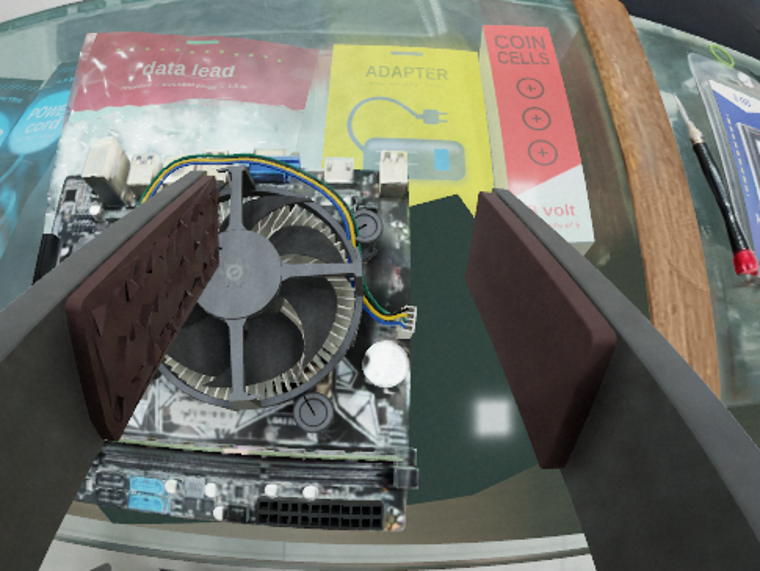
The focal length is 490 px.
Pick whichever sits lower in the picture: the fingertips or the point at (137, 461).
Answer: The point at (137, 461).
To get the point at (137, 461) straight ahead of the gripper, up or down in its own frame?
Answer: Down.
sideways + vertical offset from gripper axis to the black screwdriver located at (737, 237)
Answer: 229 millimetres to the right / 35 millimetres down.
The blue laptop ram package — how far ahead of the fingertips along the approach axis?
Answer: 177 millimetres.
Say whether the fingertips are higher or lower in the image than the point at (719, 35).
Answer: Lower.
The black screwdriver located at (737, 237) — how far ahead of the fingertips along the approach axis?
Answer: 133 millimetres.
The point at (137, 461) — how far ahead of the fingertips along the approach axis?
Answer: 43 millimetres.
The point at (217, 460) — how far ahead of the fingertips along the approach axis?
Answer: 47 millimetres.
